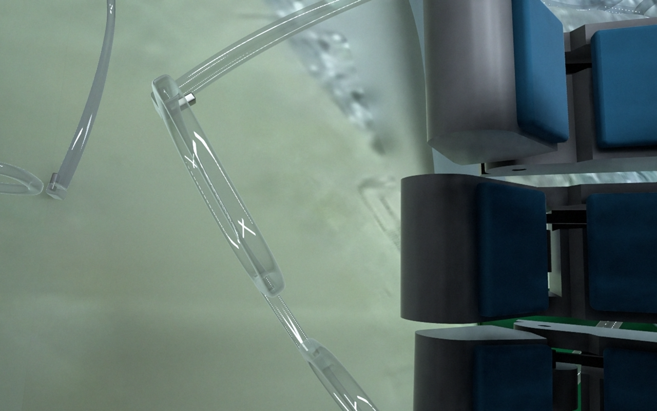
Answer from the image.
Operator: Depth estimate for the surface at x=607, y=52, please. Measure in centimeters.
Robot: 8.8 cm.
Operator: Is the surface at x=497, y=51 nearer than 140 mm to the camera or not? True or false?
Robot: True.
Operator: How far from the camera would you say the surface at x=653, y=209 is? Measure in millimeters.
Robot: 88 mm.
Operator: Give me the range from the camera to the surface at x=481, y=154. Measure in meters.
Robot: 0.089 m.
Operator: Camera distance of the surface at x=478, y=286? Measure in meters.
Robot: 0.078 m.
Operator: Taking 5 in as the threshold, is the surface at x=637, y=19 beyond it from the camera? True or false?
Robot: False.
